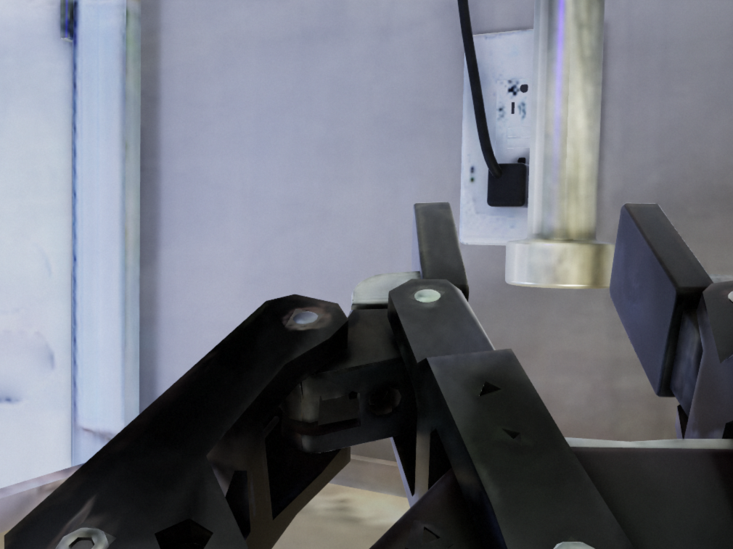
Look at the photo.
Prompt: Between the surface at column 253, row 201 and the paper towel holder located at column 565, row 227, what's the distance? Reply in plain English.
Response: approx 34.0 centimetres

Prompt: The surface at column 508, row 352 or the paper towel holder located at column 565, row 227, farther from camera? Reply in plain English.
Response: That's the paper towel holder located at column 565, row 227.

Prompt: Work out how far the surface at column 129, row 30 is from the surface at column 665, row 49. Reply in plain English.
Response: That's roughly 37.1 centimetres.

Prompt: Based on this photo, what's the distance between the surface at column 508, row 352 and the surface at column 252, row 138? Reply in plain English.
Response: Somewhere around 48.2 centimetres.

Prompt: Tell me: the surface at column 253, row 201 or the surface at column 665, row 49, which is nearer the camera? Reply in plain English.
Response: The surface at column 665, row 49 is nearer the lens.

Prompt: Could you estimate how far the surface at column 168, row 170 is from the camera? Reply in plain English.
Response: I'd say 60.1 centimetres.

